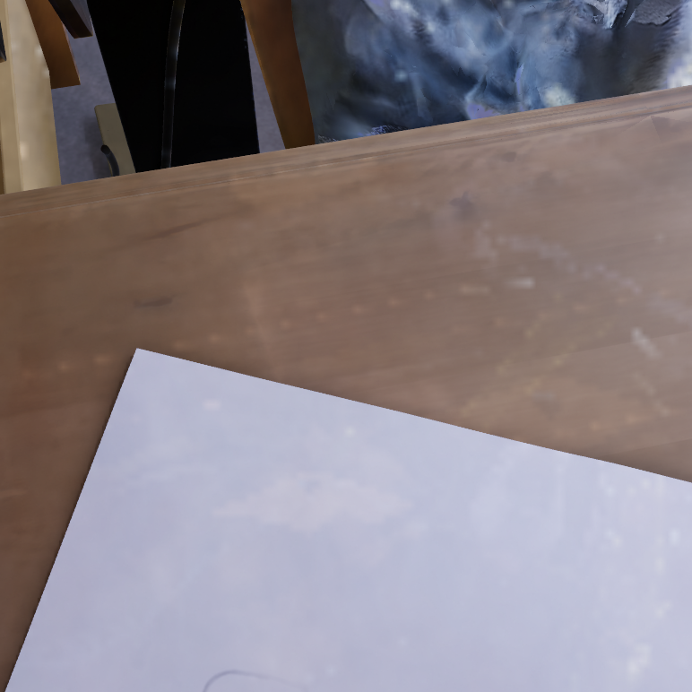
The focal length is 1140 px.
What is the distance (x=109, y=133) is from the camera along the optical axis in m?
1.381

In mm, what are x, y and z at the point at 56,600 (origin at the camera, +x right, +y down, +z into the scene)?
(-97, 85, 384)

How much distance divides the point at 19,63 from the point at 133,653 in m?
0.327

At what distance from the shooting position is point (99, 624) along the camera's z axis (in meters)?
0.380

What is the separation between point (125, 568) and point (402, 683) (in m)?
0.100

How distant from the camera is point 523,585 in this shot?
1.268 feet

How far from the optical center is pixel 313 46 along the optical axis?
0.539m

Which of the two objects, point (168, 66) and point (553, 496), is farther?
point (168, 66)

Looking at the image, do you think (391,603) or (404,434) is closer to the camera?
(391,603)

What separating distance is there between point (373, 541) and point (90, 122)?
1139 millimetres

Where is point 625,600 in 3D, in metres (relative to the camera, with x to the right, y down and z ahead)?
(0.094, 0.086, 0.384)

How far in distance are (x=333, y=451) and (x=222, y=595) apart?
64 mm

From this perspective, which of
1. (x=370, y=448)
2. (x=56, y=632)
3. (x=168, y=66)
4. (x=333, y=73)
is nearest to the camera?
(x=56, y=632)

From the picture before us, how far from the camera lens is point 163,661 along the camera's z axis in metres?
0.375

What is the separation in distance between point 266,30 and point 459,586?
13.46 inches

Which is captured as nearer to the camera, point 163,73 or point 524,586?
point 524,586

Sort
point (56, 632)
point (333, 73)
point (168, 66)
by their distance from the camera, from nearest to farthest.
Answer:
point (56, 632) → point (333, 73) → point (168, 66)

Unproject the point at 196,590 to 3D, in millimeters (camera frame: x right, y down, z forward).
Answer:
(-50, 82, 385)

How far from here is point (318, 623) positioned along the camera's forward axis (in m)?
0.380

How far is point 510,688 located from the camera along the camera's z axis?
0.371m

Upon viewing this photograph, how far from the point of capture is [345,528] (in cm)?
39.5

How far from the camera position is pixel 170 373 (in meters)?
0.420

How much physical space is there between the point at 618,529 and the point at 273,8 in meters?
0.340
